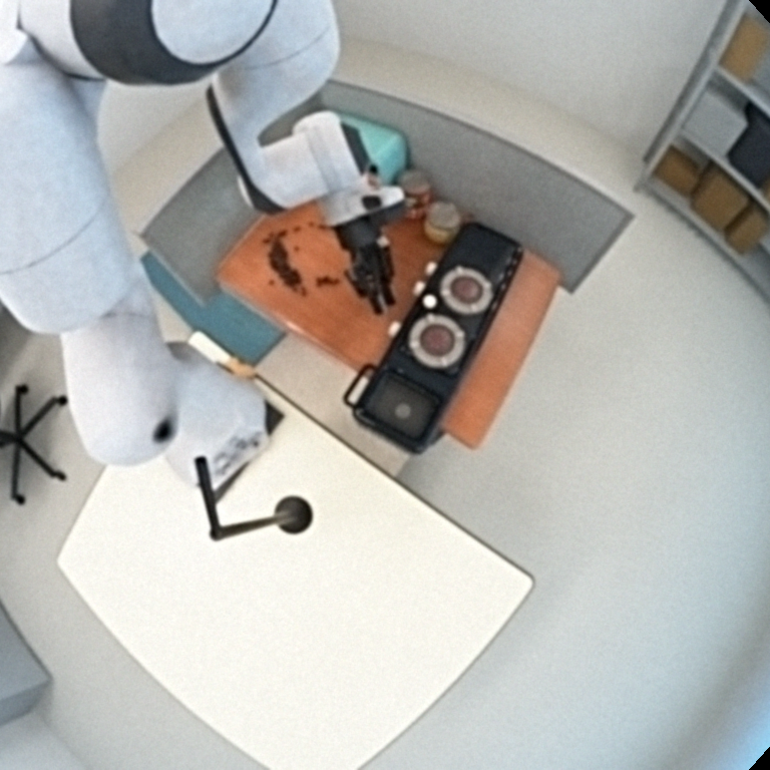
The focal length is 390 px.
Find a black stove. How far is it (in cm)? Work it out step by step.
Position in the image: (474, 269)
Opposite edges: (406, 315), (477, 356)
Apparent size = √((477 − 406)² + (356 − 315)²) = 82 px
Physical size ≈ 13.7 cm
Distance from the camera = focal length × physical size ÷ apparent size = 390 × 13.7 ÷ 82 = 65.2 cm
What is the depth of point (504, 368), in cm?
65.4
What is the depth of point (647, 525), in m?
1.137
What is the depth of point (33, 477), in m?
1.478
